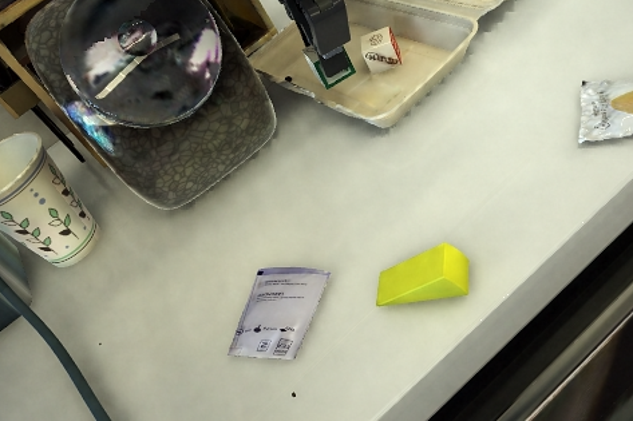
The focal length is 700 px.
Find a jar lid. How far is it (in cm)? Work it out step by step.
Position in the image: (163, 42)
Endpoints: (61, 65), (220, 42)
Size in pixels = √((220 − 61)² + (65 − 42)²) = 161 px
Real size ≈ 12.7 cm
Depth = focal length × real size / size in pixels = 700 × 12.7 / 161 = 55.2 cm
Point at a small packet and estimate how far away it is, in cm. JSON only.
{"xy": [272, 321], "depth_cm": 51.5}
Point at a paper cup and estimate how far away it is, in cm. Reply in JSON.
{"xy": [30, 191], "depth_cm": 61.3}
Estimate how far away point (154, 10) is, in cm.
56.7
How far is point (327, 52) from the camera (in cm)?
54.0
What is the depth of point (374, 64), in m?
0.677
